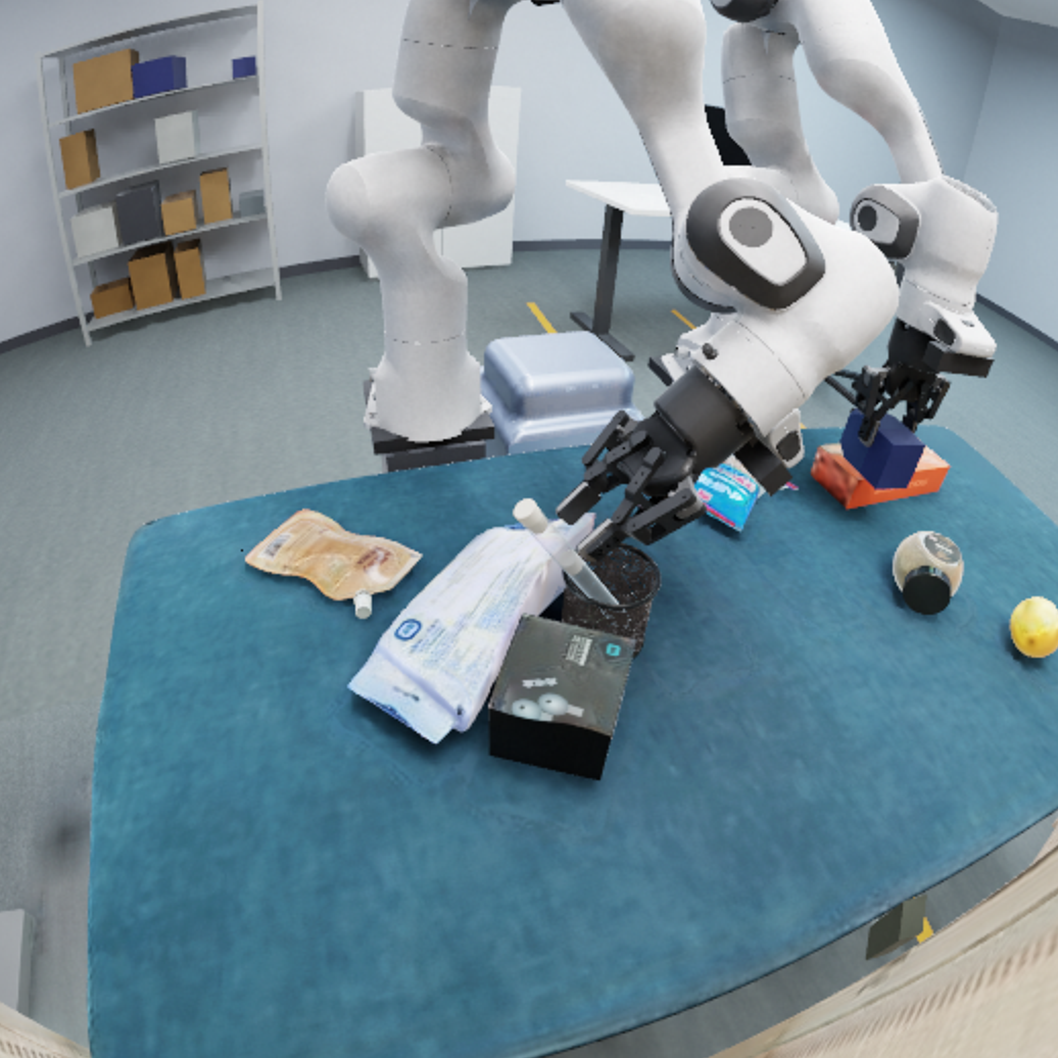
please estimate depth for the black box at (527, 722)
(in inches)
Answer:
20.0
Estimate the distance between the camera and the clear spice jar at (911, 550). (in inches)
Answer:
28.5
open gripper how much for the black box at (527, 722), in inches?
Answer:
3.9
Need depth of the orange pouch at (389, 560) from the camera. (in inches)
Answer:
27.2
